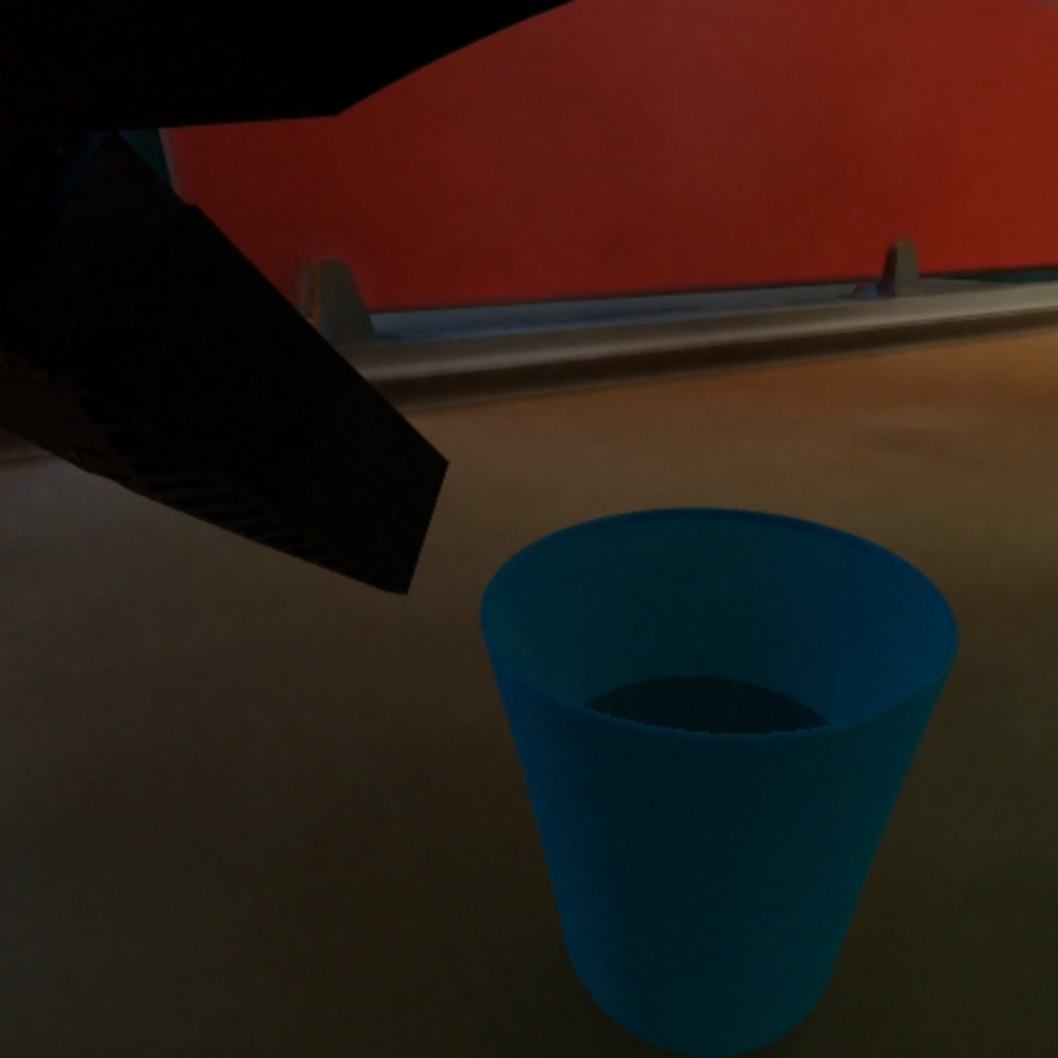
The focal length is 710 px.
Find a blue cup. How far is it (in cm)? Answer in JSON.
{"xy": [662, 655], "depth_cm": 16.6}
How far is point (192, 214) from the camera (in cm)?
8.0
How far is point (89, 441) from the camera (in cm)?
8.8
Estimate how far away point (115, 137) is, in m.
0.072
